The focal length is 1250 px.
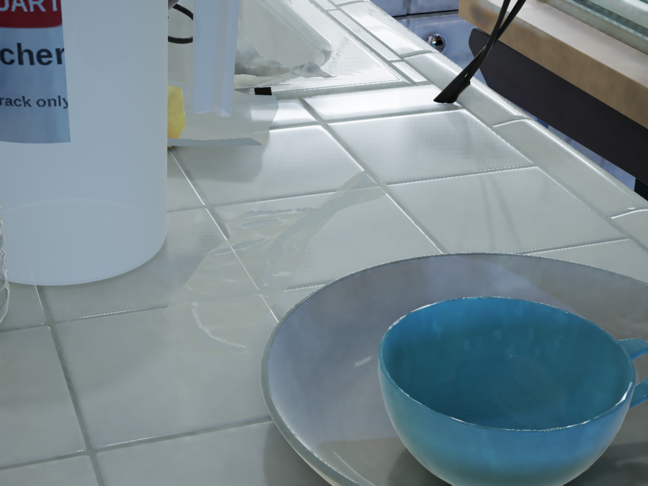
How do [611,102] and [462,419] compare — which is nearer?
[462,419]

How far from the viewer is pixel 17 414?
55.7 centimetres

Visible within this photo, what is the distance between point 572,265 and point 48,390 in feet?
0.86

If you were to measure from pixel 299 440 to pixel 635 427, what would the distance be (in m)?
0.16

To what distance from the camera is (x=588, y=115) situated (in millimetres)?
1113

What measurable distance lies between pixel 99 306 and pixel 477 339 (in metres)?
0.21

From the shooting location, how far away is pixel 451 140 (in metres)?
0.86

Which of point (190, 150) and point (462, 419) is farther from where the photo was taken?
point (190, 150)

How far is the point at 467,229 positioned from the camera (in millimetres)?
735

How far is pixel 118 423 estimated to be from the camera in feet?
1.81

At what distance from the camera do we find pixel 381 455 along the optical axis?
52.4cm

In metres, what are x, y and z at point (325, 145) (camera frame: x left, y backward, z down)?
(-0.001, -0.847, -0.066)

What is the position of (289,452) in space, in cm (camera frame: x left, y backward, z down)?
(1.5, -53.6, 9.0)

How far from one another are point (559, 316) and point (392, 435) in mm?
88

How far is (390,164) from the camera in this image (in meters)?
0.82

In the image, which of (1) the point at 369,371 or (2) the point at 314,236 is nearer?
(1) the point at 369,371

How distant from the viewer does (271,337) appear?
1.820 feet
